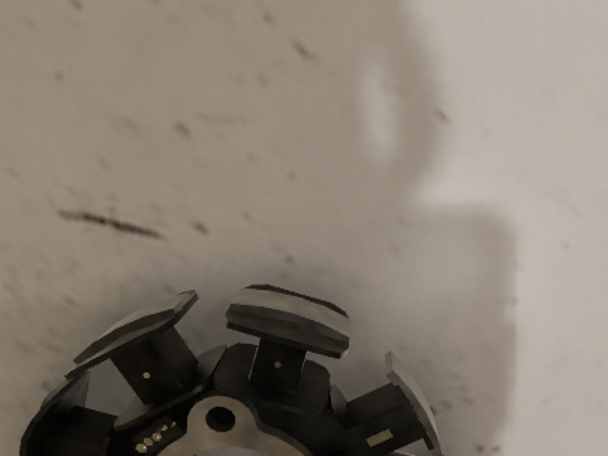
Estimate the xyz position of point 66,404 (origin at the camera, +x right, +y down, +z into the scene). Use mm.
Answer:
(-48, 37, 108)

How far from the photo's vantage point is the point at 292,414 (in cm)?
9.7

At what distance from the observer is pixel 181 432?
0.10 metres

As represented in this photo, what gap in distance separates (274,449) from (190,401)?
0.02 meters

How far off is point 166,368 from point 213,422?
1.4cm

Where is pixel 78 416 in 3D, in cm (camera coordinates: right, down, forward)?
(-4.7, 4.0, 11.0)

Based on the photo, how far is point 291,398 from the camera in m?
0.09

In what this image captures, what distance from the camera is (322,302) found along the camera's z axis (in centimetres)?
10.7

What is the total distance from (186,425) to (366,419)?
0.115 ft

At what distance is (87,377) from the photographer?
0.379ft

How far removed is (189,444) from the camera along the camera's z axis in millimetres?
98

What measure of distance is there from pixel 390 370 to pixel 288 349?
0.065 ft

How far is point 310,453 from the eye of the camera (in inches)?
3.87

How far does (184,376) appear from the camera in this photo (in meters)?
0.10

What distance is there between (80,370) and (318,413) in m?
0.04

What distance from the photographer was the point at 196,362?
4.20 inches

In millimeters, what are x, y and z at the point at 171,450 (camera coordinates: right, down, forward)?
(-25, 43, 99)

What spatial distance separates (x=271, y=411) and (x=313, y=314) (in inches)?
0.82
